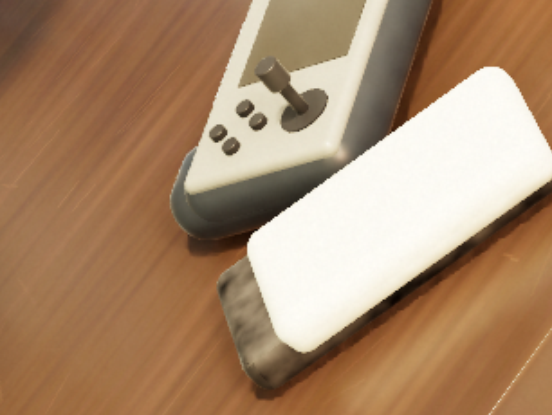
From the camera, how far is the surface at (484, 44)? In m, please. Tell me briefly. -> Looks like 1.35 metres.
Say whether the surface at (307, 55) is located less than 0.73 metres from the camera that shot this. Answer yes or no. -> No
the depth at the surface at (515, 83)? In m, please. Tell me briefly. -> Roughly 1.29 metres.
